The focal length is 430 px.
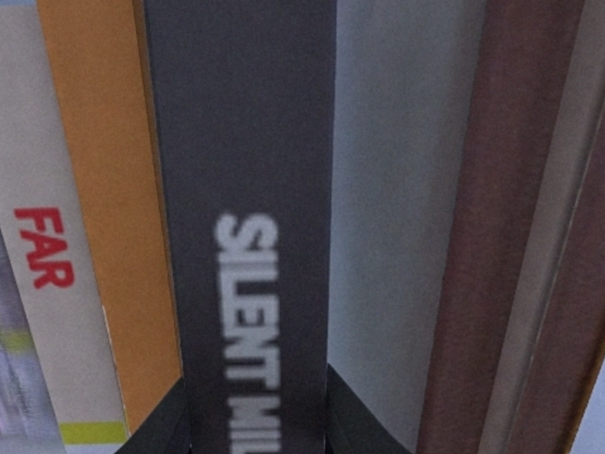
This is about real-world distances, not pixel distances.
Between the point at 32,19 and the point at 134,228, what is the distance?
2.45 inches

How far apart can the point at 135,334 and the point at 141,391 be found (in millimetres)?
26

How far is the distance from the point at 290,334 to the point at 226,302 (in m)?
0.013

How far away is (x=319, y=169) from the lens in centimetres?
6.6

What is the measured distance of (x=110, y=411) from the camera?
160mm

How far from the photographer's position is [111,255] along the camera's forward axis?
0.418 ft

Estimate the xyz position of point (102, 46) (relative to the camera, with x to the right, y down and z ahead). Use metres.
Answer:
(-0.052, -0.047, 0.102)

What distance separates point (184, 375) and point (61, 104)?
79 millimetres

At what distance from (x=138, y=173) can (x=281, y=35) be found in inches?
2.96

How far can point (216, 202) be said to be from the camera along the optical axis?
66mm

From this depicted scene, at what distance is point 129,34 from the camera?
101 millimetres

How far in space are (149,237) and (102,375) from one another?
2.47 inches

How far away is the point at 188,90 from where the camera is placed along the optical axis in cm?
5.9

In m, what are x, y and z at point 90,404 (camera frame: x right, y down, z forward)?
(-0.082, 0.067, 0.157)

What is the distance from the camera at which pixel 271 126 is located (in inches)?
2.47

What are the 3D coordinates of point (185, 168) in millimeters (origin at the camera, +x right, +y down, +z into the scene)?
(-19, -9, 64)

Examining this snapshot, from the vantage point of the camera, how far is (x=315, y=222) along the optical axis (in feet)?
0.229

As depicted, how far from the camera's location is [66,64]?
10.2 cm
